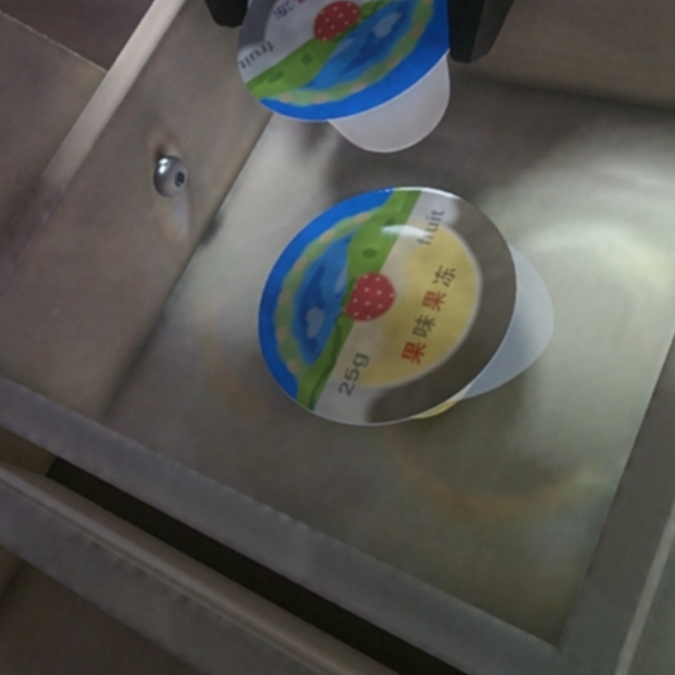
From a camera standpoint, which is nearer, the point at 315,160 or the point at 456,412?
the point at 456,412

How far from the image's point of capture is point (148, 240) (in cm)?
19.2

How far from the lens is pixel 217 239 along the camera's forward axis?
20.7 cm

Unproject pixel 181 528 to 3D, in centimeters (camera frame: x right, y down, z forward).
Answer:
(-3.6, 4.4, 18.3)

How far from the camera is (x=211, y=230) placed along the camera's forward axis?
8.23 inches

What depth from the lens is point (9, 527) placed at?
0.457 feet

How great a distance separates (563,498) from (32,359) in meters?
0.12

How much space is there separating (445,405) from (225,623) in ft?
0.20

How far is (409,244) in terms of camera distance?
5.83 inches

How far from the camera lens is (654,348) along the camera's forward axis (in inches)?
6.16

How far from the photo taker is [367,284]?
0.15 m

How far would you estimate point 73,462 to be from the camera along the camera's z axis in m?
0.14

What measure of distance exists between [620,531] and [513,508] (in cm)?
5.2

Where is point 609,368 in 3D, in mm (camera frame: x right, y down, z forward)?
(55, 6, 158)

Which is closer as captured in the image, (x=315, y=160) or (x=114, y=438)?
(x=114, y=438)

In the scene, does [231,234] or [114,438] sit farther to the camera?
[231,234]
